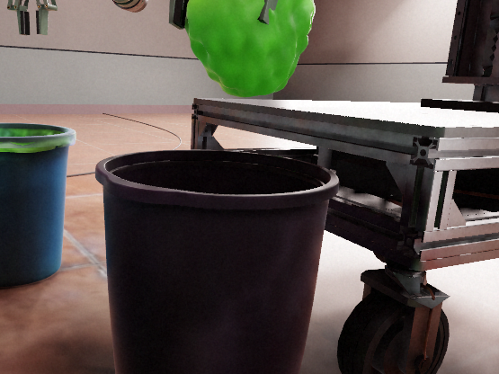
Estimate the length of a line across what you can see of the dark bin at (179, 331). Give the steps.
Actual size: about 21.0 cm
Opposite edges: (107, 281), (316, 281)
Apparent size = 316 - 107 = 209 px
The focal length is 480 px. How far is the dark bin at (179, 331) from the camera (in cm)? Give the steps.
Depth = focal length * actual size / apparent size = 480 * 21.0 / 209 = 48.2 cm
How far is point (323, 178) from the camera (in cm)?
52.9
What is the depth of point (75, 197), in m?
1.626
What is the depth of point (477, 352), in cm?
75.7
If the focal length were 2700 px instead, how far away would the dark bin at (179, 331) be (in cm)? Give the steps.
Depth = focal length * actual size / apparent size = 2700 * 21.0 / 209 = 271.3 cm
